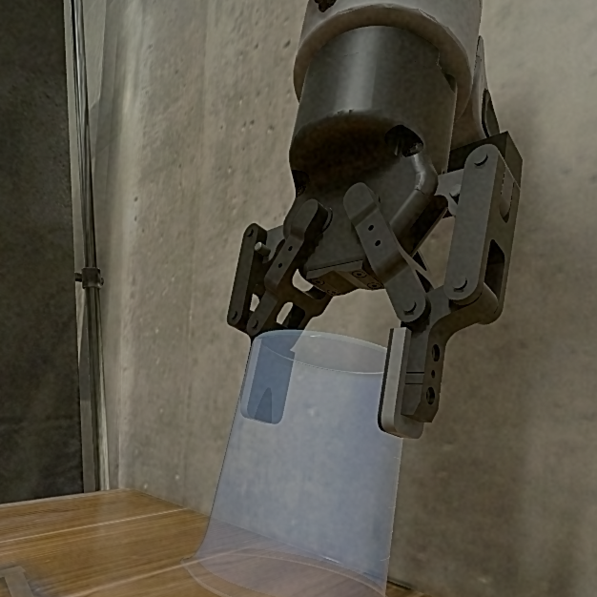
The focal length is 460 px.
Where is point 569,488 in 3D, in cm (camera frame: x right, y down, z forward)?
(17.5, 12.4, 27.4)

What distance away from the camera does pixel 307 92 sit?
0.221m

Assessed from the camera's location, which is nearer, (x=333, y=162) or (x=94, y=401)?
(x=333, y=162)

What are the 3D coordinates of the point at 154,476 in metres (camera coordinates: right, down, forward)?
(-0.211, 0.264, 0.637)

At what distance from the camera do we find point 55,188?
741 mm

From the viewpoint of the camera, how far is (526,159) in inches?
13.66

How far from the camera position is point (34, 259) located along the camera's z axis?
0.701 m

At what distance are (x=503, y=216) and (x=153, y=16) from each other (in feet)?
3.009

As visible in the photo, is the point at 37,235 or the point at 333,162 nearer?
the point at 333,162

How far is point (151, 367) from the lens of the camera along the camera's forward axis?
2.286 ft

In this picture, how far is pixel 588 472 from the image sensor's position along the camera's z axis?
0.884 feet

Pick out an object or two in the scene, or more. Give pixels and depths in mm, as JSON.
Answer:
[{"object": "translucent cup", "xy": [319, 499], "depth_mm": 141}]

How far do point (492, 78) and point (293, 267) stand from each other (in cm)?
27.4

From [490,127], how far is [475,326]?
141 mm

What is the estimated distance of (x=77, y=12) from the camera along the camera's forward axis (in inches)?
32.12

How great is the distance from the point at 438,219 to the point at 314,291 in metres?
0.072

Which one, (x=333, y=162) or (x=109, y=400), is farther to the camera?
(x=109, y=400)

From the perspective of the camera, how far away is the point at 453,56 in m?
0.219
